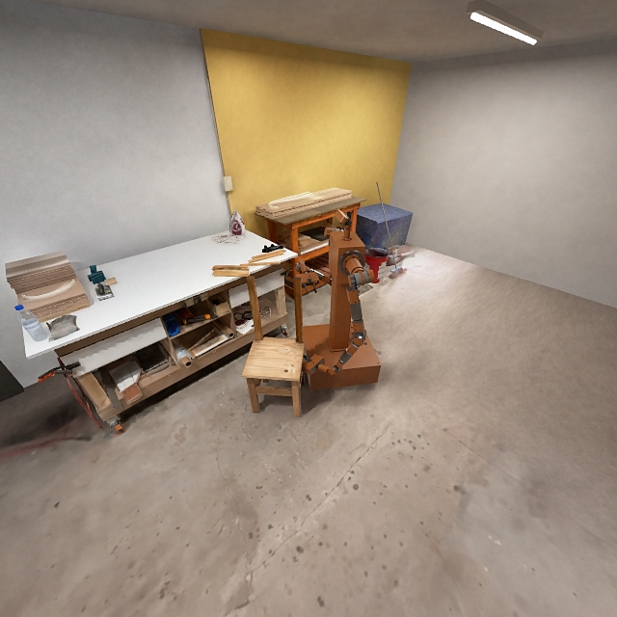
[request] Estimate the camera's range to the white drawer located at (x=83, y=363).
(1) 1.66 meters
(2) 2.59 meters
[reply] (1)
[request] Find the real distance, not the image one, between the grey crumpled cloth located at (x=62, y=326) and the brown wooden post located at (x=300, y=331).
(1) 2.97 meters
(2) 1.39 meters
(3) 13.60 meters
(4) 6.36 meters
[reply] (2)
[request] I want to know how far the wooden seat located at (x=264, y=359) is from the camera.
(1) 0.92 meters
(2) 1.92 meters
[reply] (2)
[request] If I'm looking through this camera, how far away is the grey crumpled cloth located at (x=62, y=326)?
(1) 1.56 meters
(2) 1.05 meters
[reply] (1)
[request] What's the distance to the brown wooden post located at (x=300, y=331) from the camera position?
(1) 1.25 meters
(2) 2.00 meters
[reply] (2)
